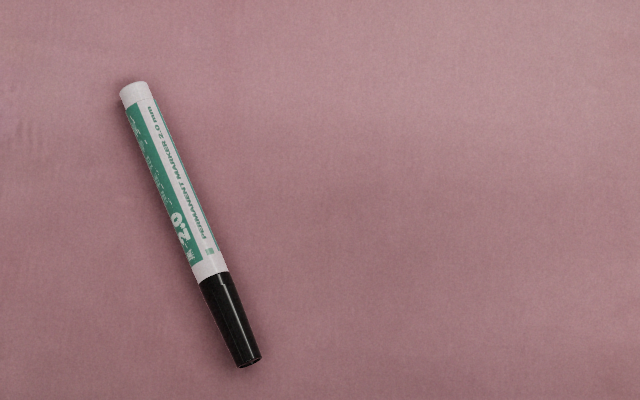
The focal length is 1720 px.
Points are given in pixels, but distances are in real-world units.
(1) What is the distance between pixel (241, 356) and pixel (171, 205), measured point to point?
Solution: Straight line: 79 millimetres.
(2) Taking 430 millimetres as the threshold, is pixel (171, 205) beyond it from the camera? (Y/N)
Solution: Y.
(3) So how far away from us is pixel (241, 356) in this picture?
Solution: Maybe 788 millimetres.
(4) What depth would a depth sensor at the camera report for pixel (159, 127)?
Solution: 815 millimetres or so.
